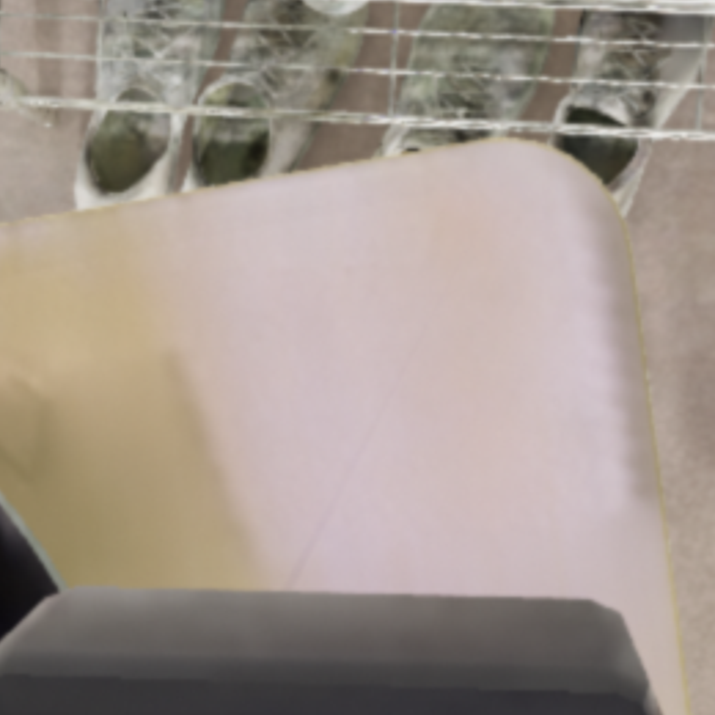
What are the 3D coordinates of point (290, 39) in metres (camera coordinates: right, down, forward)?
(-0.058, -0.267, 1.321)

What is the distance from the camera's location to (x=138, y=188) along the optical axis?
1.33 m

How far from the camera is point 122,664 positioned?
13.5cm

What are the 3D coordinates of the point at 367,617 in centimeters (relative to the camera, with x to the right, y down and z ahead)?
(0.1, 2.6, 14.9)

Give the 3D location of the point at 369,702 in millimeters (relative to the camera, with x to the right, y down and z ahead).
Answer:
(1, 31, 132)

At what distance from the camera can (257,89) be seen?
1.31 m

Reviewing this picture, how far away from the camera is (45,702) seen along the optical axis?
0.436 ft

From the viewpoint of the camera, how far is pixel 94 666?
5.31 inches

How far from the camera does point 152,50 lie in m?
1.32

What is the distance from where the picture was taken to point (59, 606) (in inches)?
6.01

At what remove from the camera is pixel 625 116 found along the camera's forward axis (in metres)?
1.27

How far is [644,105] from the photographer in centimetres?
128.0
